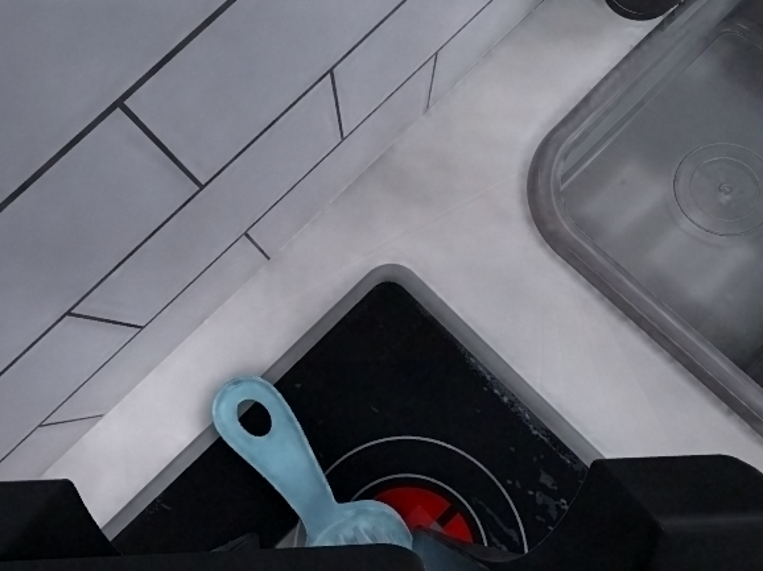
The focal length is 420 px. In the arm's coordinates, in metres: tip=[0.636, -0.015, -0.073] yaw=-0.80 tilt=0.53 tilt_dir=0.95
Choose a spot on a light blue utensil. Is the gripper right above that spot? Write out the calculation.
Light blue utensil: at (305, 479)
Where the gripper would land: (339, 528)
Error right in the image ≈ -0.013 m
Error up in the image ≈ 0.018 m
Image right, in the arm's axes = (cos(yaw), sin(yaw)) = (cos(-0.80), sin(-0.80)) = (0.697, -0.717)
Image up, in the arm's axes = (-sin(yaw), cos(yaw)) = (0.717, 0.697)
Move = error right · image right + error up · image up = -0.013 · (0.697, -0.717) + 0.018 · (0.717, 0.697) = (0.004, 0.022) m
New position = tip + move = (0.636, -0.015) + (0.004, 0.022) = (0.640, 0.007) m
Length of the move = √(0.004² + 0.022²) = 0.022 m
Lined up (within 0.02 m)? 0.022 ≥ 0.02, so no
